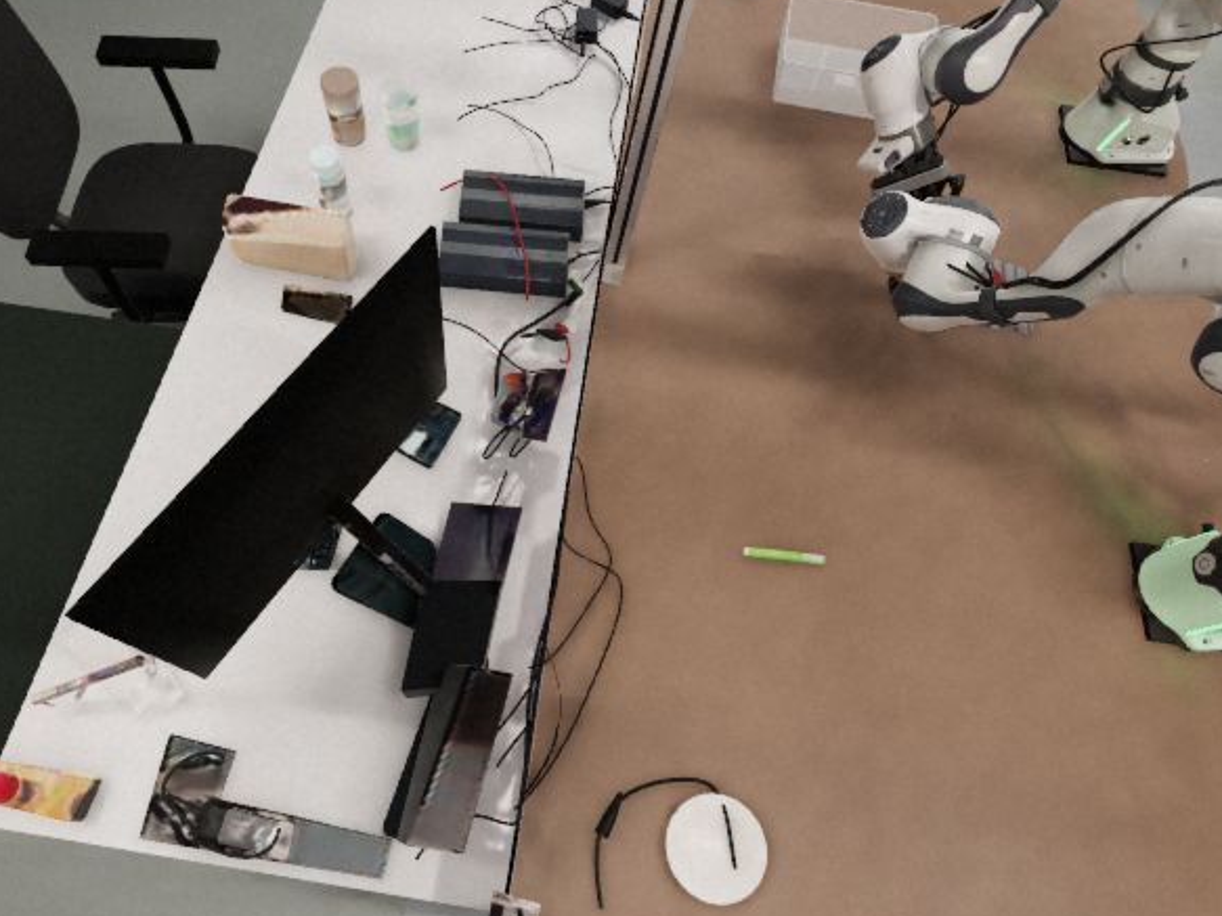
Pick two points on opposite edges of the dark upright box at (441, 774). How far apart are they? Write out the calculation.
Actual size ≈ 22.5 cm
Edges: (420, 848), (472, 667)
Size in the image = √((472 - 420)² + (848 - 667)²) = 188 px
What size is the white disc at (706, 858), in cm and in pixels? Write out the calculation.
Actual size ≈ 13.9 cm
Edges: (681, 884), (752, 813)
Size in the image = √((752 - 681)² + (884 - 813)²) = 100 px
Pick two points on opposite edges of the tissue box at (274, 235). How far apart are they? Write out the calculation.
Actual size ≈ 23.6 cm
Edges: (222, 226), (356, 249)
Size in the image = √((356 - 222)² + (249 - 226)²) = 136 px
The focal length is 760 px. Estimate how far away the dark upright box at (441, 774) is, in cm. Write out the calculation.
Distance from the camera = focal length · actual size / size in the image = 760 · 22.5 / 188 = 91.0 cm
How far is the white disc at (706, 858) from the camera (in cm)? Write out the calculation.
Distance from the camera = focal length · actual size / size in the image = 760 · 13.9 / 100 = 105.6 cm
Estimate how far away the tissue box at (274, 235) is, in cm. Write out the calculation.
Distance from the camera = focal length · actual size / size in the image = 760 · 23.6 / 136 = 131.9 cm
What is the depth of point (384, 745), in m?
1.099
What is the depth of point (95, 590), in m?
0.704
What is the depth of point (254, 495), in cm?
81.7
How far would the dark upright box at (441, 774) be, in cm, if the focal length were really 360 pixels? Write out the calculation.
Distance from the camera = focal length · actual size / size in the image = 360 · 22.5 / 188 = 43.1 cm
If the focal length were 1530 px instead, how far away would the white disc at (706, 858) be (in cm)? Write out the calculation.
Distance from the camera = focal length · actual size / size in the image = 1530 · 13.9 / 100 = 212.7 cm
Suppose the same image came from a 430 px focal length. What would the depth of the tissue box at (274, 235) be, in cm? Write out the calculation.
Distance from the camera = focal length · actual size / size in the image = 430 · 23.6 / 136 = 74.6 cm
